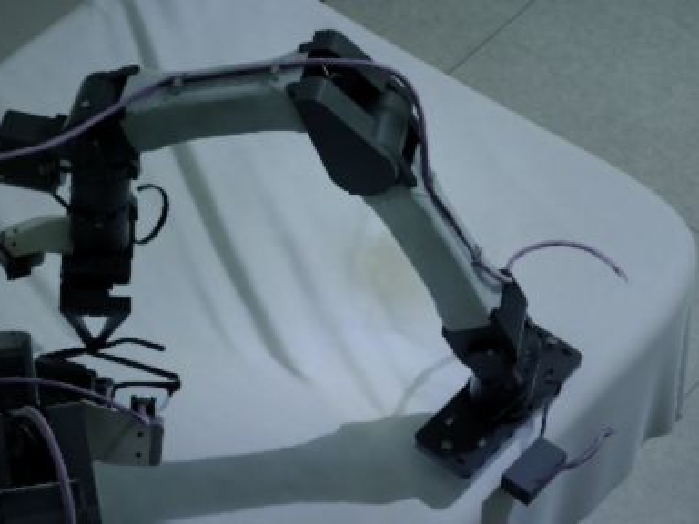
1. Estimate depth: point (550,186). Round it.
2.6m
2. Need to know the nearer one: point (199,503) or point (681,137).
point (199,503)
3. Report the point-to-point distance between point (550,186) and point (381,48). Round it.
0.3m
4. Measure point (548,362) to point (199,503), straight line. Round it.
0.4m
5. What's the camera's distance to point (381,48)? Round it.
2.7m
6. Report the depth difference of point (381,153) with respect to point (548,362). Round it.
-0.3m
